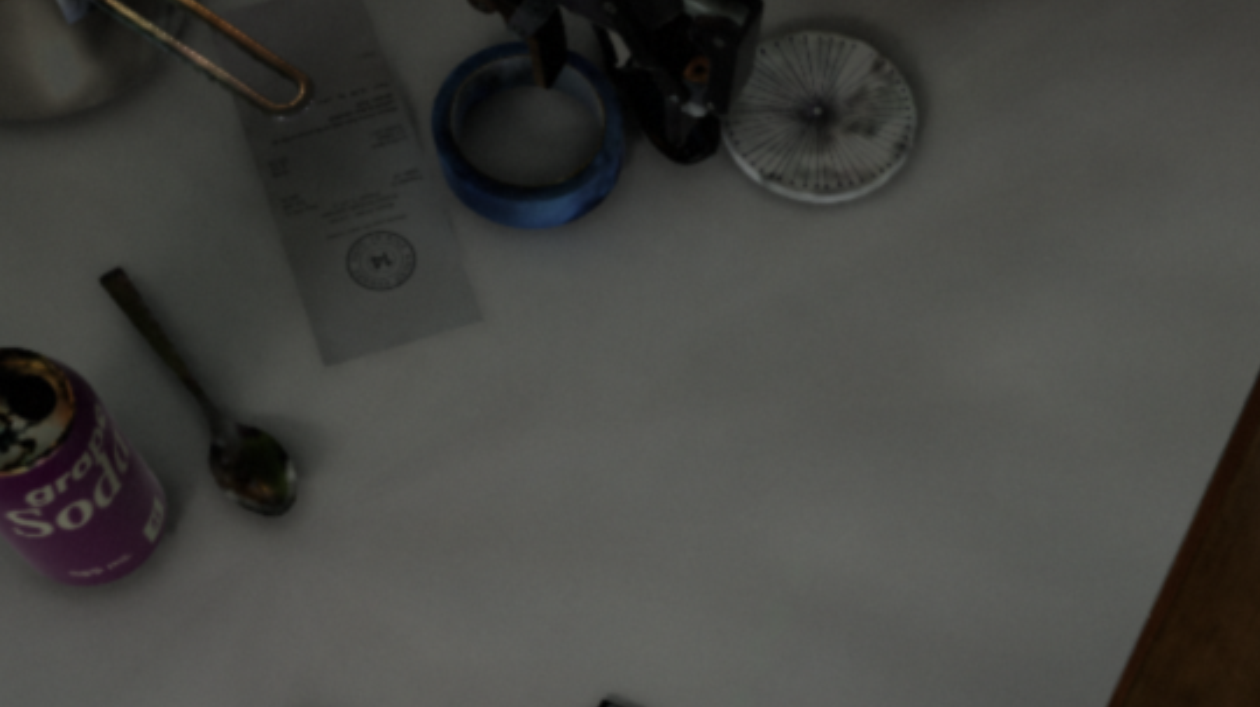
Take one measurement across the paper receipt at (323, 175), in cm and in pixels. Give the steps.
Real span ≈ 7.9 cm
Endpoints: (266, 195), (417, 144)
Apparent span = √((417 − 266)² + (195 − 144)²) = 159 px
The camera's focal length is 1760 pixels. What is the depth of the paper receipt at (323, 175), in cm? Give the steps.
Distance = focal length × real span / apparent span = 1760 × 7.9 / 159 = 87.4 cm
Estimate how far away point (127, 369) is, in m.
0.837
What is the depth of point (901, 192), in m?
0.917
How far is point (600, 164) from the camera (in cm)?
87.4
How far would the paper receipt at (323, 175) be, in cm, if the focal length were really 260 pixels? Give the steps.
Distance = focal length × real span / apparent span = 260 × 7.9 / 159 = 12.9 cm
